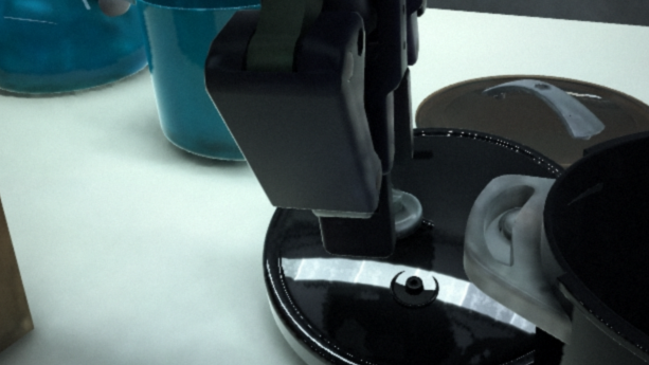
**I'd like the distance from the camera to the surface at x=264, y=235. Tell me briefly.**
About 0.324 metres.

**The surface at x=264, y=235 is how far from the surface at x=235, y=98? Tell me briefly.**
Around 0.186 metres.

**is the surface at x=211, y=325 closer than 0.35 metres to the camera**
Yes.

**Estimate how far from the lens the surface at x=235, y=98 is. Answer in a sentence.**
It's roughly 0.142 metres from the lens.

**I'm wondering how far the surface at x=90, y=38 is from the surface at x=41, y=306. Tell me briefly.**
Roughly 0.245 metres.

**Can you tell me which is farther away, the surface at x=278, y=10 or the surface at x=384, y=303? Tell me briefly.**
Farther: the surface at x=384, y=303

